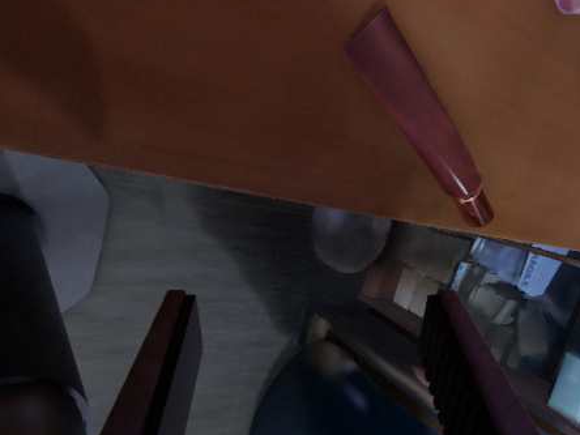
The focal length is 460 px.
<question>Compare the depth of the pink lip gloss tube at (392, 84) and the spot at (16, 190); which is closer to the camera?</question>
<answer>The closer one is the pink lip gloss tube at (392, 84).</answer>
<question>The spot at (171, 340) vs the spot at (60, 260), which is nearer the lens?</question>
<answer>The spot at (171, 340) is closer to the camera.</answer>
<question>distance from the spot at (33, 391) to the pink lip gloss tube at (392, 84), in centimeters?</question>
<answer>Looks like 49.4 centimeters.</answer>
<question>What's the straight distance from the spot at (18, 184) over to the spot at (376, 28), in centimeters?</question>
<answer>Just about 113.9 centimeters.</answer>
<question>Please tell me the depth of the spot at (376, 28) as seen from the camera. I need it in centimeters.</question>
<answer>Approximately 18.3 centimeters.</answer>
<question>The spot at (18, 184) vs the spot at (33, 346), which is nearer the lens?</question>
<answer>The spot at (33, 346) is the nearer one.</answer>
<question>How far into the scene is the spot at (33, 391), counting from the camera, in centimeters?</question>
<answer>About 48.8 centimeters from the camera.</answer>
